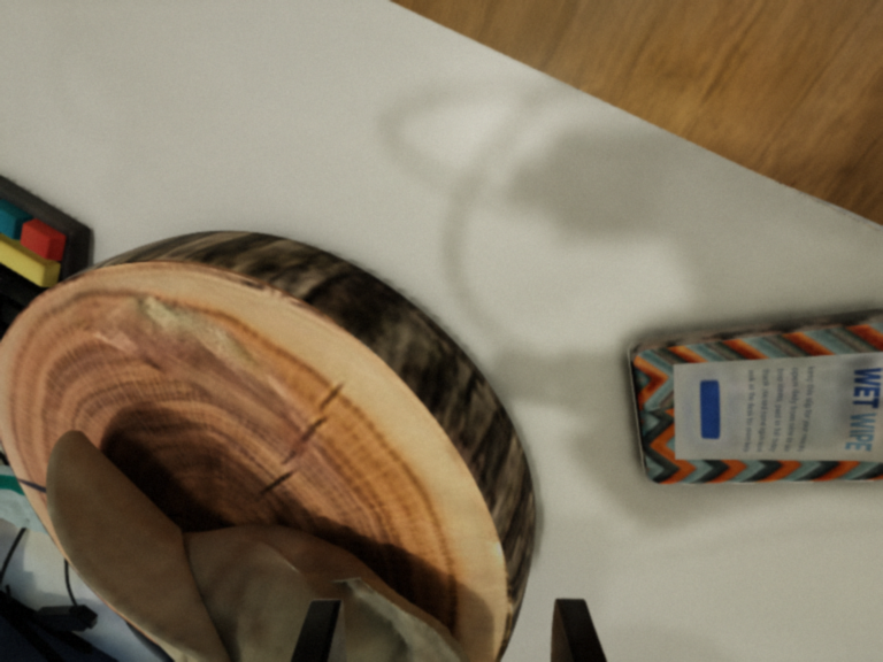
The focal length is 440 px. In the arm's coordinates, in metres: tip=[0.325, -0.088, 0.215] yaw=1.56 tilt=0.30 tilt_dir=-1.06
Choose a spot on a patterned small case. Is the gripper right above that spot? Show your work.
Patterned small case: at (655, 367)
Going straight down, the gripper lands at: (515, 354)
Gap right in the picture: about 0.066 m
Gap up in the picture: about 0.009 m, after correcting for the viewing angle (in raw pixels, the point is below the landing spot)
Picture right, in the arm's axes = (cos(yaw), sin(yaw)) = (cos(1.56), sin(1.56)) = (0.011, 1.000)
Picture up, in the arm's axes = (-sin(yaw), cos(yaw)) = (-1.000, 0.011)
Move = gap right * picture right + gap up * picture up = 0.066 * (0.011, 1.000) + 0.009 * (-1.000, 0.011) = (-0.008, 0.066) m
Goal = tip + move = (0.325, -0.088) + (-0.008, 0.066) = (0.317, -0.022) m
Distance to move = sqrt((-0.008)^2 + 0.066^2) = 0.066 m
Lined up (within 0.02 m)? 0.066 >= 0.02, so no
